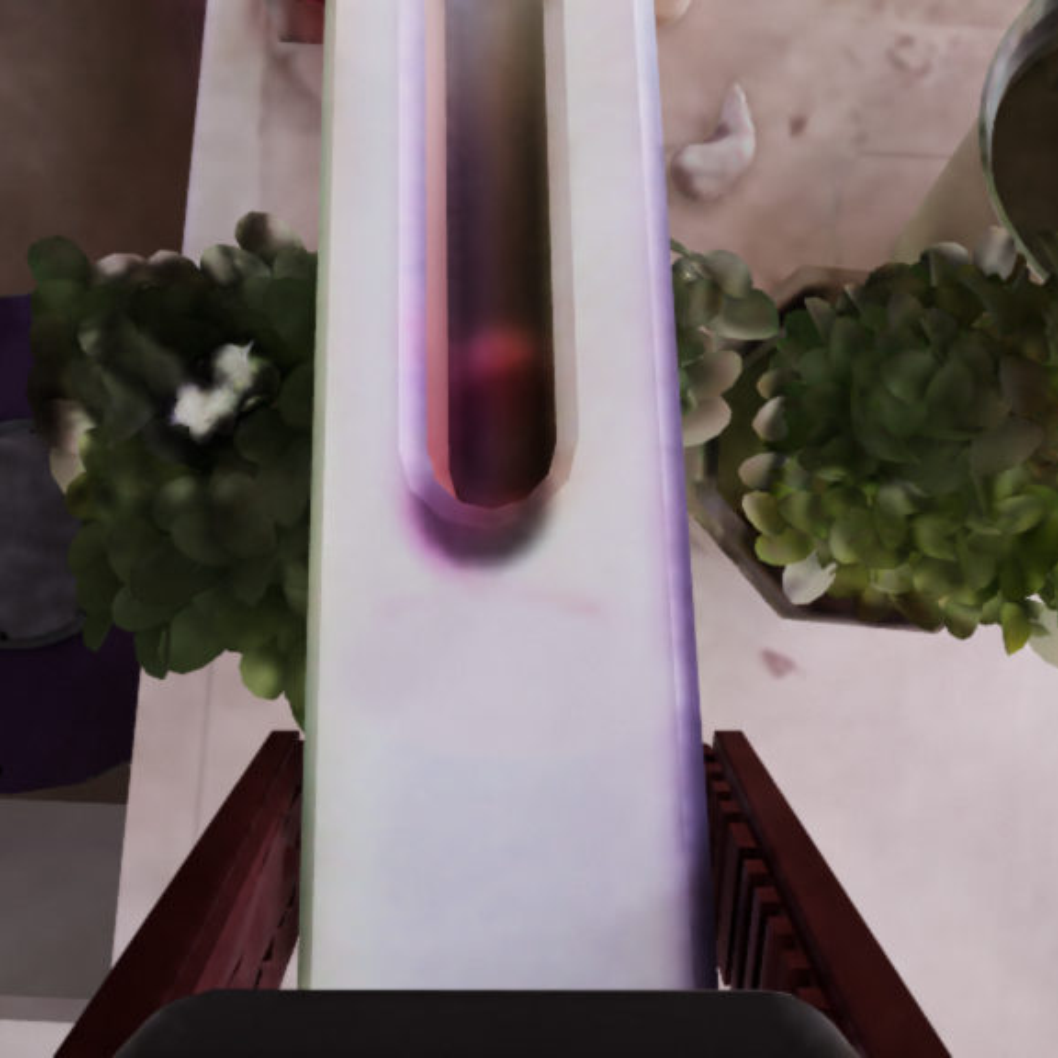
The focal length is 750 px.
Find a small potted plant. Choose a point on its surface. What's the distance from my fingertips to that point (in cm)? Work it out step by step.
Where the fingertips would meet: at (506, 800), depth: about 10.7 cm
Small potted plant: at (943, 467), depth: about 31.8 cm
Forward = object depth - fingertip depth = 31.8 - 10.7 = 21.1 cm
Right of the fingertips: about 18.4 cm
Down from the fingertips: about -6.5 cm
Straight-line distance = sqrt(forward^2 + right^2 + down^2) = sqrt(21.1^2 + 18.4^2 + (-6.5)^2) = 28.7 cm
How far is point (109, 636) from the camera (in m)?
0.815
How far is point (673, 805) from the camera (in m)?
0.085
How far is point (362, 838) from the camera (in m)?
0.090
